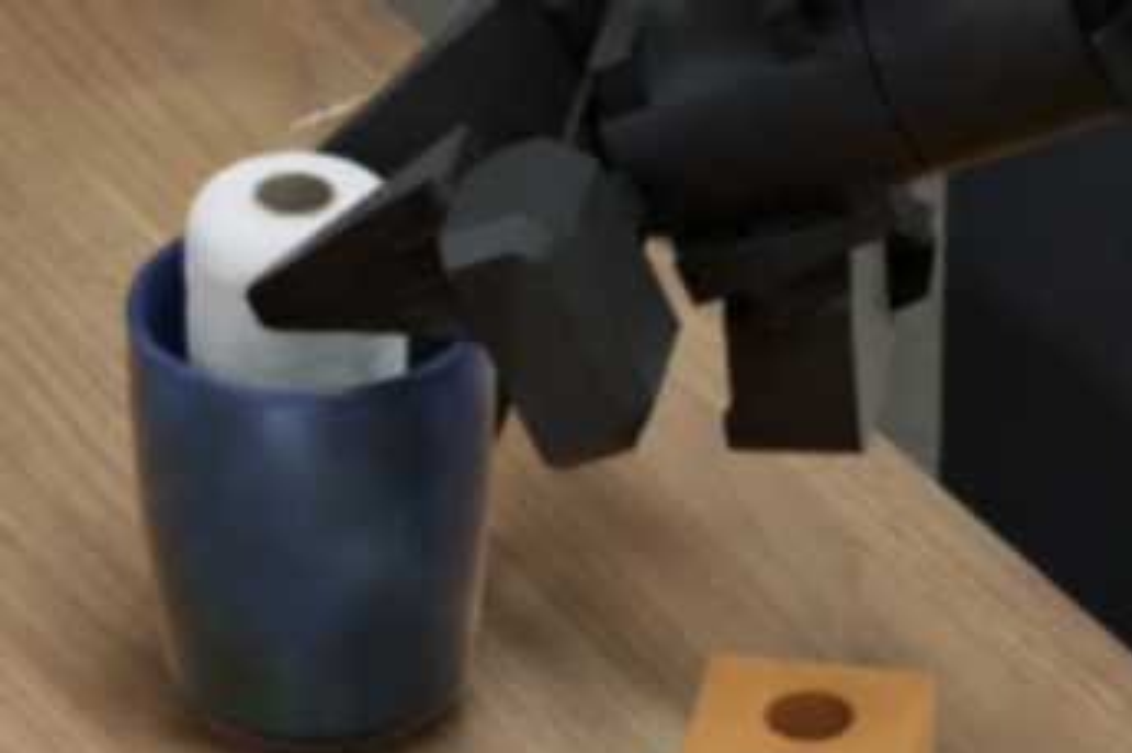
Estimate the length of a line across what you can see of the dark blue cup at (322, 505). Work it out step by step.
Physical size ~ 8.1 cm
Opposite edges: (134, 475), (486, 531)
Size in pixels = sqrt((486 - 134)**2 + (531 - 475)**2) = 356 px
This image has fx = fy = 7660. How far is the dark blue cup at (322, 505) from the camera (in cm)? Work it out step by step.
Depth = focal length * physical size / size in pixels = 7660 * 8.1 / 356 = 174.3 cm
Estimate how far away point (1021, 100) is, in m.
1.656
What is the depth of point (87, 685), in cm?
179.7
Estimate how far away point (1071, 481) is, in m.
2.293
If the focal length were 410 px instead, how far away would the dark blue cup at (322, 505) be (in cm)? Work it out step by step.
Depth = focal length * physical size / size in pixels = 410 * 8.1 / 356 = 9.3 cm
